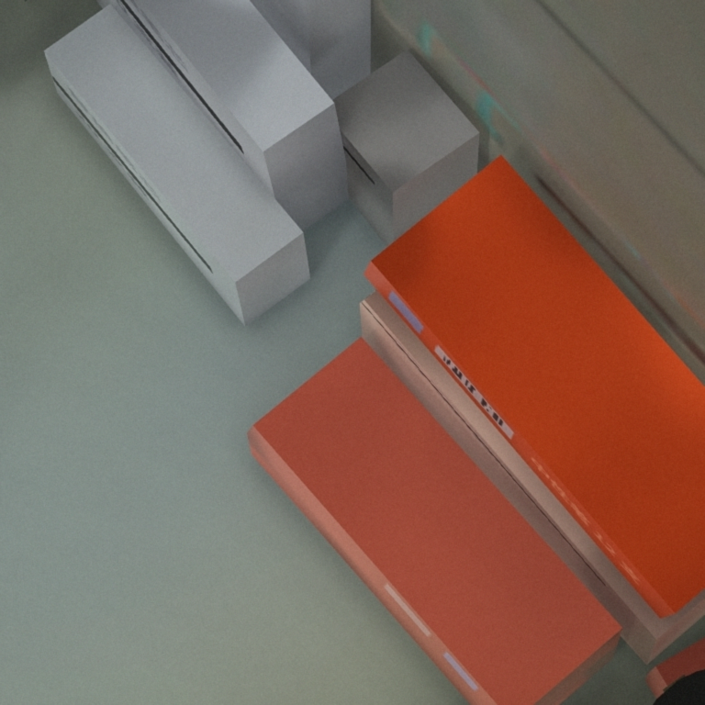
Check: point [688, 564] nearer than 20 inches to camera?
No
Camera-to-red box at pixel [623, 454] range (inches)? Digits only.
39.3
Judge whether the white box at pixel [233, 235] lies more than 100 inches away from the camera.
No
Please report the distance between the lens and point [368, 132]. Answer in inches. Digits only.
41.5
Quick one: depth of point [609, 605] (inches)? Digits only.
40.9
